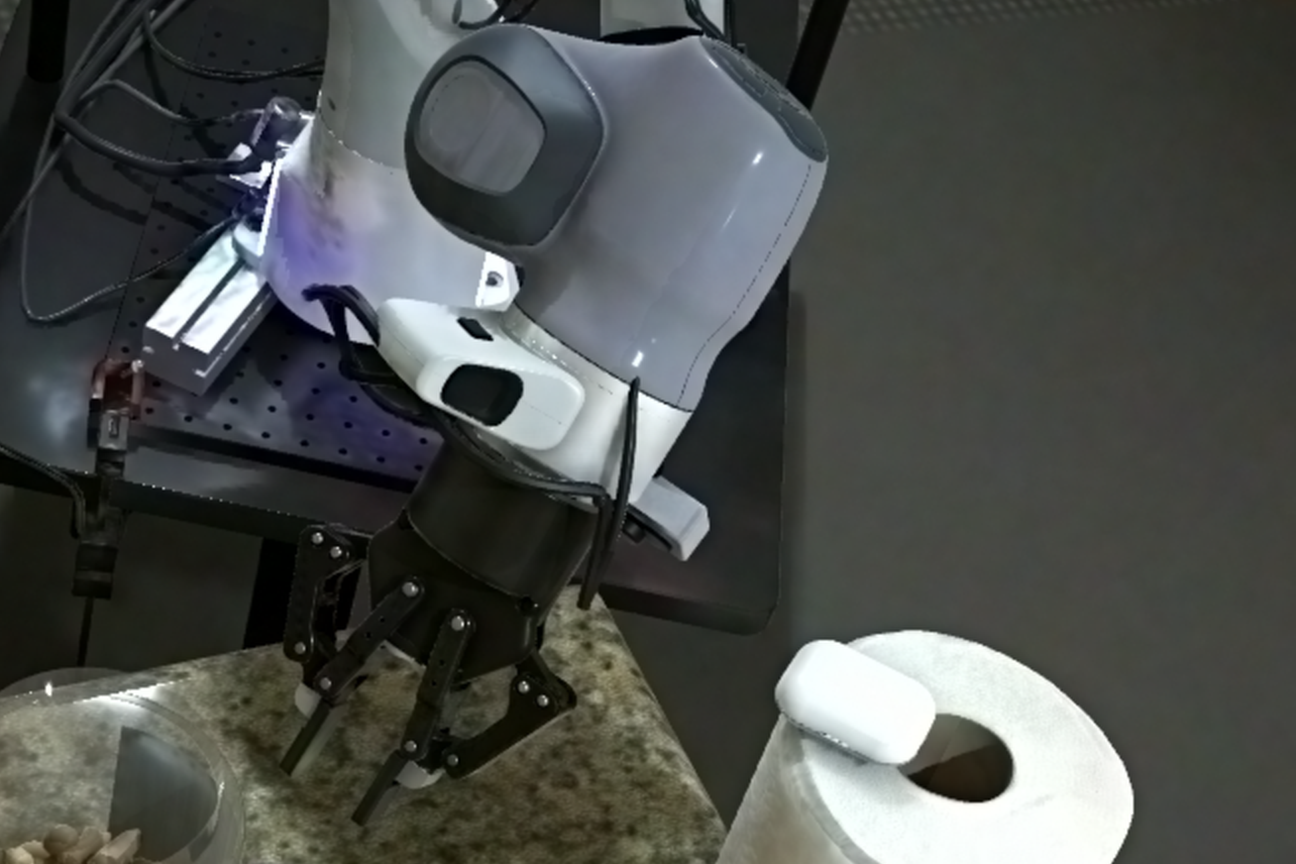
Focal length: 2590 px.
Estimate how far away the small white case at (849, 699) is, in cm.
98.6
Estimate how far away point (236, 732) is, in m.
1.274
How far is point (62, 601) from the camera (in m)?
2.518
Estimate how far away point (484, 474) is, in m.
1.053
